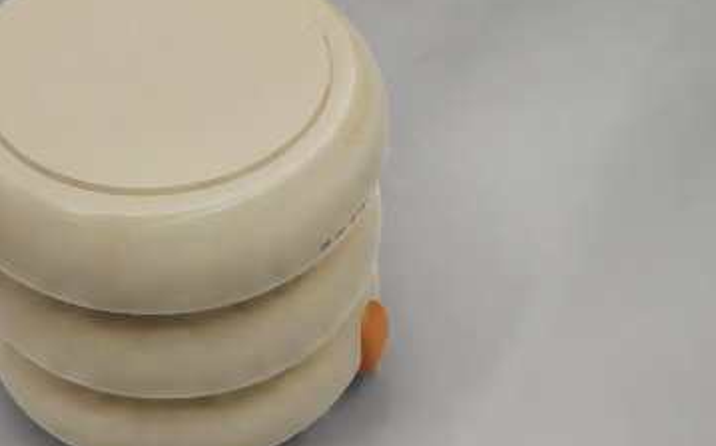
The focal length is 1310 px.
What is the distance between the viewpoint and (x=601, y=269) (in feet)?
1.265

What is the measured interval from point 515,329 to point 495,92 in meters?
0.098

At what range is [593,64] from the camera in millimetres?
446

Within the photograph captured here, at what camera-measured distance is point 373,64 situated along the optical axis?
0.307m

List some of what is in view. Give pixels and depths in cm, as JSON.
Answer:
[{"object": "cream ringed container", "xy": [182, 223], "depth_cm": 26.7}]

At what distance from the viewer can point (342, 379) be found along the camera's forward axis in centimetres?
33.3

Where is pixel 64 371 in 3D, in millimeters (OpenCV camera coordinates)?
(-67, 34, 303)

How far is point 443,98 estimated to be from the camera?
0.433 metres

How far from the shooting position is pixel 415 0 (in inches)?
18.37

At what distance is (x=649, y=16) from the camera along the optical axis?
46.4 centimetres

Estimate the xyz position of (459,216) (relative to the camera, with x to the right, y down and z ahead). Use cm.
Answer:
(3.1, -0.2, 39.9)

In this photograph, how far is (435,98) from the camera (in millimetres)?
433

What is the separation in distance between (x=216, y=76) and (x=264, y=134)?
21 mm

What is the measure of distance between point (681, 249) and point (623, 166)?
3.7cm
